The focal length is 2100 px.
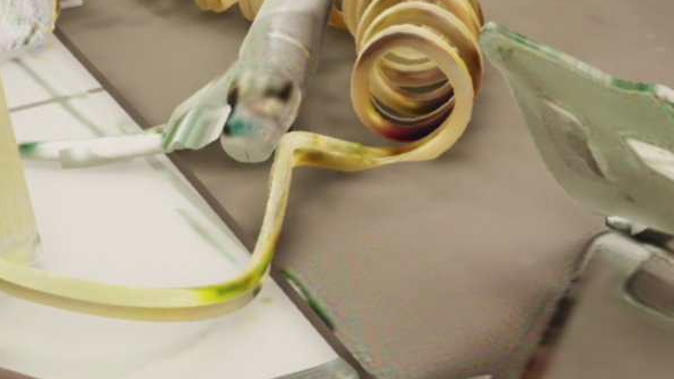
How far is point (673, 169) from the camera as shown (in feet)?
1.41

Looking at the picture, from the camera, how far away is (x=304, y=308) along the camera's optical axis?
476 mm

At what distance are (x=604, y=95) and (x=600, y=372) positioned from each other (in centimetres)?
5.9

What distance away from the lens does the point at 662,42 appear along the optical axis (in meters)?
0.61

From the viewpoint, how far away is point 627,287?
470mm

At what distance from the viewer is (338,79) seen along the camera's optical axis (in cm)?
59.7

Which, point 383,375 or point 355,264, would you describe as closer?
point 383,375

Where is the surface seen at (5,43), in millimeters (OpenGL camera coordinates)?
(-101, 44, -640)

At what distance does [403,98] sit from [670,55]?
0.09 meters

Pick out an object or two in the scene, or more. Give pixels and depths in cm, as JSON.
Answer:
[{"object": "beige coiled cord", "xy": [383, 42], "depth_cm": 53.5}, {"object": "grey stand", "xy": [659, 169], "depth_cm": 43.2}, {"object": "beige cable", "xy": [178, 306], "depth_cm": 46.2}, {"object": "grey handpiece", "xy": [261, 101], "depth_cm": 54.5}]

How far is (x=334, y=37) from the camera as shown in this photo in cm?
62.9

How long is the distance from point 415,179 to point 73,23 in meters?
0.17

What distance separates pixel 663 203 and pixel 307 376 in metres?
0.08

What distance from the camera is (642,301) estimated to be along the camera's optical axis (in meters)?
0.46

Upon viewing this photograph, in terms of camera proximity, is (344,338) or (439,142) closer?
(344,338)

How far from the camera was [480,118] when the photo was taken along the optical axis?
0.56 meters

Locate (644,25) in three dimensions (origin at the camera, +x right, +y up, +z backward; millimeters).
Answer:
(91, 49, -623)

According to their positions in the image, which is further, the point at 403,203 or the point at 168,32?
the point at 168,32
